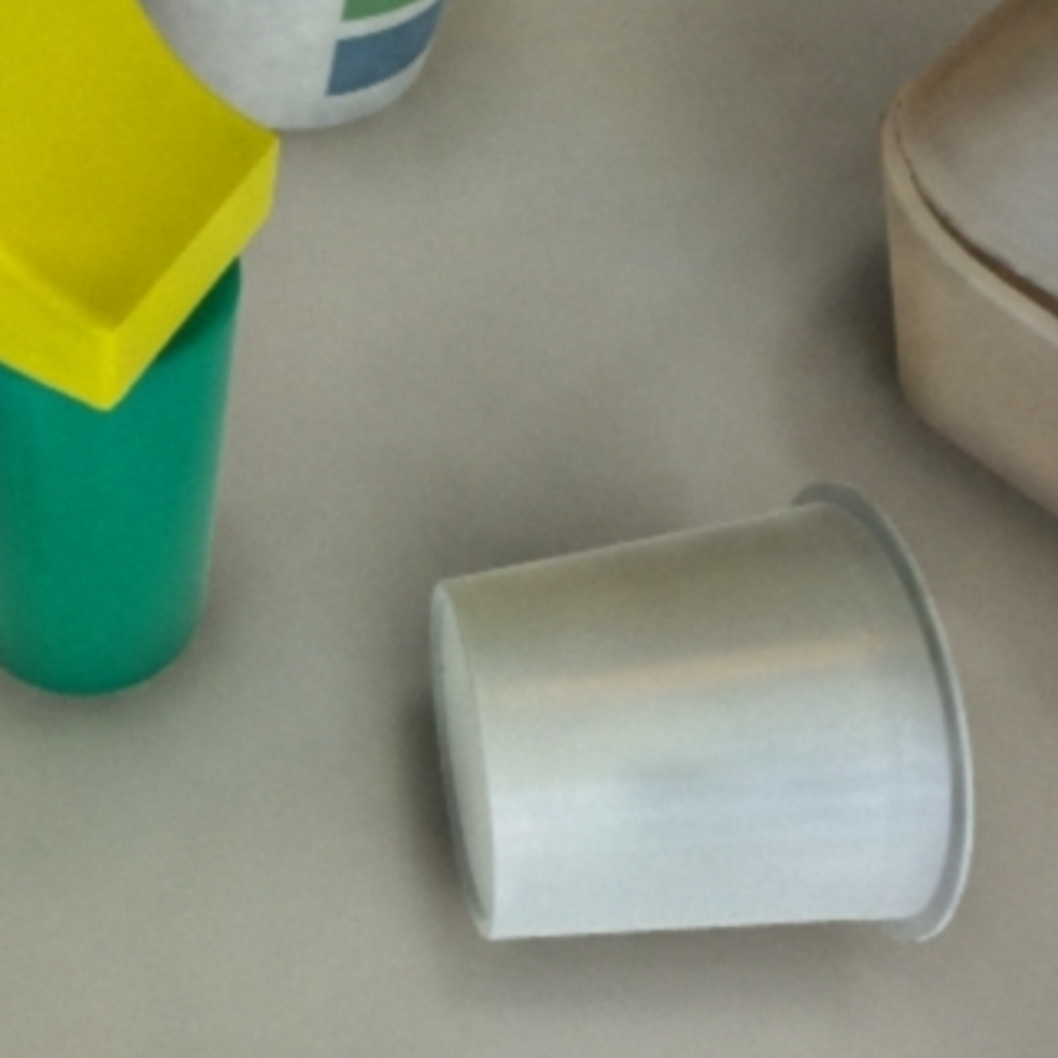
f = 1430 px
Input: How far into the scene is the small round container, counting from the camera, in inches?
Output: 5.3 inches.
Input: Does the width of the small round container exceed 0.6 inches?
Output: Yes.
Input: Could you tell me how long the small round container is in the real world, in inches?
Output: 2.2 inches.
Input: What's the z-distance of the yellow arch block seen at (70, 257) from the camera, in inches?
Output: 4.5 inches.
